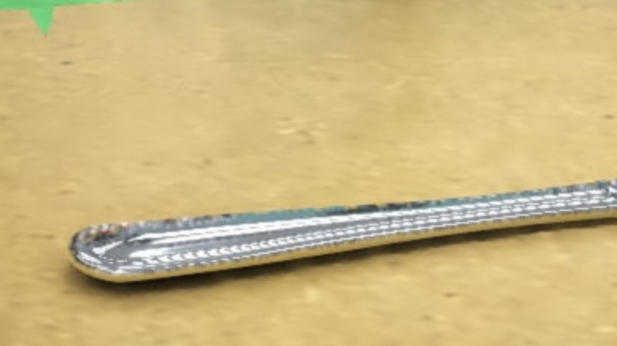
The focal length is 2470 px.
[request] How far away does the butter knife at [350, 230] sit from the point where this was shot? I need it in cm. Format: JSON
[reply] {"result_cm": 44.6}
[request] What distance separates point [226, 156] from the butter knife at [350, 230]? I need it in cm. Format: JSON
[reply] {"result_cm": 5.4}
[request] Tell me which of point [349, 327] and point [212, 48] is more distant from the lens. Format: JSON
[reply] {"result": "point [212, 48]"}
